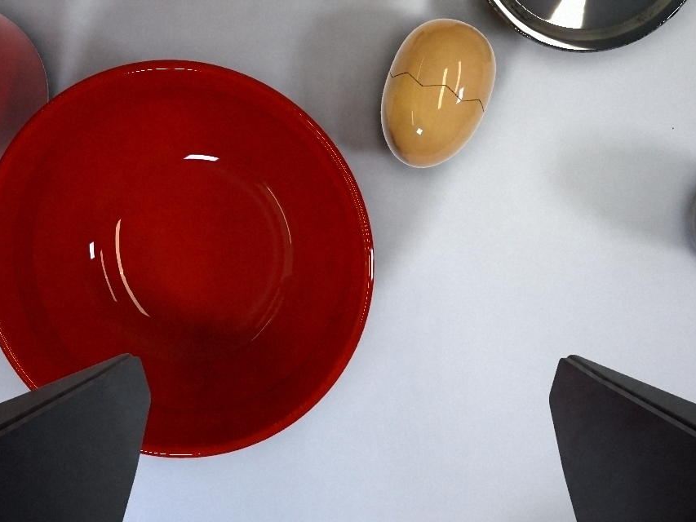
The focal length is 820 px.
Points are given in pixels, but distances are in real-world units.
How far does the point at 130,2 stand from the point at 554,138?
20.4cm

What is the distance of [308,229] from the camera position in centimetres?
37.5

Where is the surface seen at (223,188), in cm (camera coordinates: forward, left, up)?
(38.3, 5.8, 3.4)

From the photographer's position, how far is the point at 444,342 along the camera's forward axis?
391mm

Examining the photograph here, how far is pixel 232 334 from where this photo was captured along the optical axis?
1.280 ft

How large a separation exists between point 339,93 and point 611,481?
29.4 cm

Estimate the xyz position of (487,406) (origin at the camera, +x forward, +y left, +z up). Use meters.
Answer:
(0.393, -0.067, -0.070)

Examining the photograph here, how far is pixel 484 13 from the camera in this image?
1.211 ft

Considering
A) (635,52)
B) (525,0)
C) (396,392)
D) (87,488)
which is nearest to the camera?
(87,488)

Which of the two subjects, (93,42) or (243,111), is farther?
(93,42)

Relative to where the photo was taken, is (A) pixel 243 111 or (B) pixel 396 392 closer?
(A) pixel 243 111

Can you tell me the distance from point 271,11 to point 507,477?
246mm

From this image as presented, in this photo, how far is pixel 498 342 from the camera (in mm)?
389

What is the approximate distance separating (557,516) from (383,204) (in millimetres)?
173

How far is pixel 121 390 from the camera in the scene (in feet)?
0.393

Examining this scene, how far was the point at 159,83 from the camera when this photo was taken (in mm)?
335

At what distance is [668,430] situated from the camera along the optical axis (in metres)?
0.088

